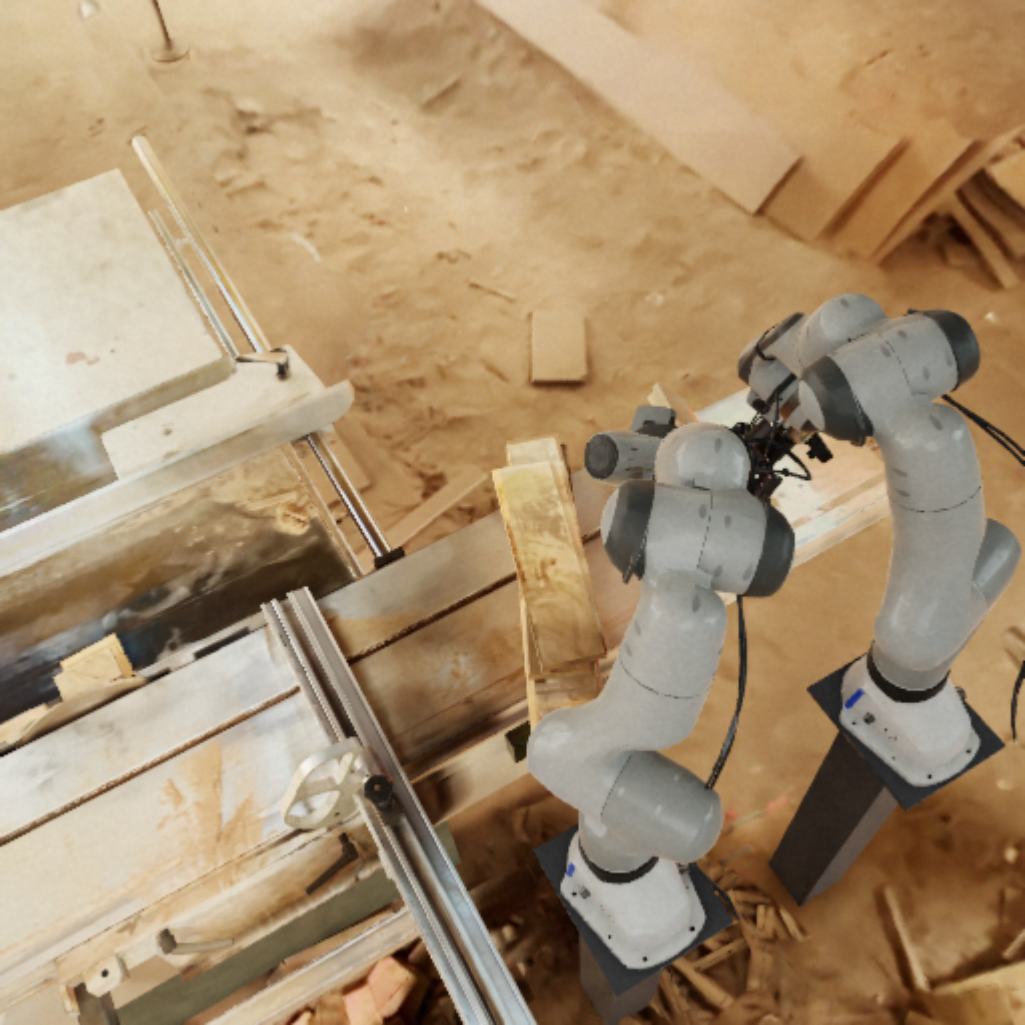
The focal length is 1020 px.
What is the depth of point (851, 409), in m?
1.215
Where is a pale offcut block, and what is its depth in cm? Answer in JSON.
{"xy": [107, 667], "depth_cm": 172.0}
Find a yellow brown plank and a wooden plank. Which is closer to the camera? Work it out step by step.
Yellow brown plank: at (555, 591), depth ≈ 160.2 cm
Wooden plank: at (535, 445), depth ≈ 179.2 cm
Comparison: 160.2 < 179.2
Answer: yellow brown plank
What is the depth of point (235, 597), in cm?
182.5
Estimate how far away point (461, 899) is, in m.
1.441
